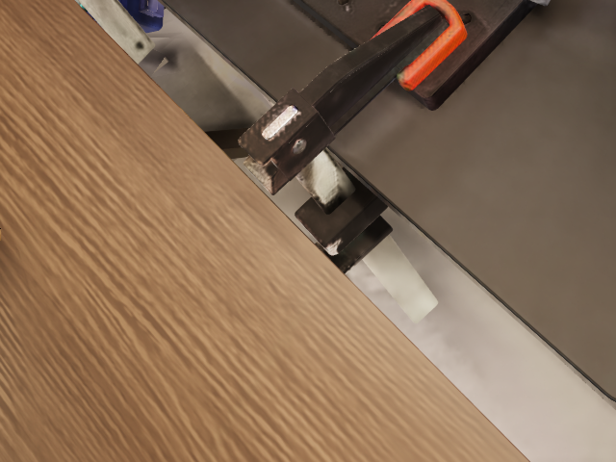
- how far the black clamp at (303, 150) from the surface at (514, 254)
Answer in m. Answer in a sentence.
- The distance from the black clamp at (303, 150) to the surface at (514, 254) is 0.096 m.
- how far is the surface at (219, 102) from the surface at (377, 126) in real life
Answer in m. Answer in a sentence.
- Between the surface at (377, 126) and the surface at (219, 102), the distance is 0.790 m.
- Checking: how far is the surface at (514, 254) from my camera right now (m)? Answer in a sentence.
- The distance from the camera to the surface at (514, 254) comes out to 0.576 m.
